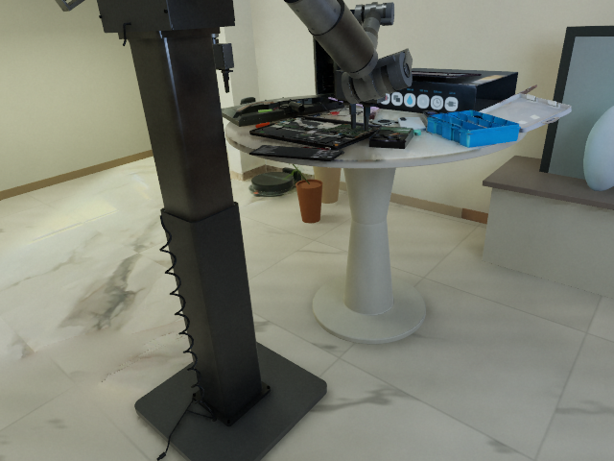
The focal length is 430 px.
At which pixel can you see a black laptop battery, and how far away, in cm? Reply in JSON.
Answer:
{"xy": [274, 152], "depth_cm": 120.5}

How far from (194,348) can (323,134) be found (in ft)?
2.54

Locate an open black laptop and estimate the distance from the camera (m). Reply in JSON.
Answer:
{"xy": [326, 135], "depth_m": 1.324}

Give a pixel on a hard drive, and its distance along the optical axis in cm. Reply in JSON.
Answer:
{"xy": [398, 138], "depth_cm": 119.6}

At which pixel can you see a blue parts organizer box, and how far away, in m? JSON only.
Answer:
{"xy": [507, 123], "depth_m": 1.222}

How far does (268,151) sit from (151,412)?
950 mm

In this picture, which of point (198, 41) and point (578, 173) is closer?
point (198, 41)

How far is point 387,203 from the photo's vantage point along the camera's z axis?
167.0 centimetres

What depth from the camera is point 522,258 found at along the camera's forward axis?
2.11 m

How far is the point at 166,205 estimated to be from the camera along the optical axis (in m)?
1.16

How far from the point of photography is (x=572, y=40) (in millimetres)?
1847

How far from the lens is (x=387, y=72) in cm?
92.5

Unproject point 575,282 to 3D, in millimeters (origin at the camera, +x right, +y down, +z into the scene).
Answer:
(1227, 239, 1988)

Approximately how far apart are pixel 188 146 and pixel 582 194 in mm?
1668

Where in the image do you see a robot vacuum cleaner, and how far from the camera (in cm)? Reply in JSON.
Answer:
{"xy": [284, 182], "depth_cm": 323.9}

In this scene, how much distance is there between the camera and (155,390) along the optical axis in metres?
1.53

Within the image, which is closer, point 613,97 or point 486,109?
point 486,109

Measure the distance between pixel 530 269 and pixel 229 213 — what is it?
160.5 cm

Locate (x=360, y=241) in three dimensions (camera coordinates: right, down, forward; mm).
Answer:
(212, 44, 1730)

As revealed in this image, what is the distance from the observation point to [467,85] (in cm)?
142.6

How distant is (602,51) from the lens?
5.873ft

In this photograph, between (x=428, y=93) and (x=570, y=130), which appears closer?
(x=428, y=93)
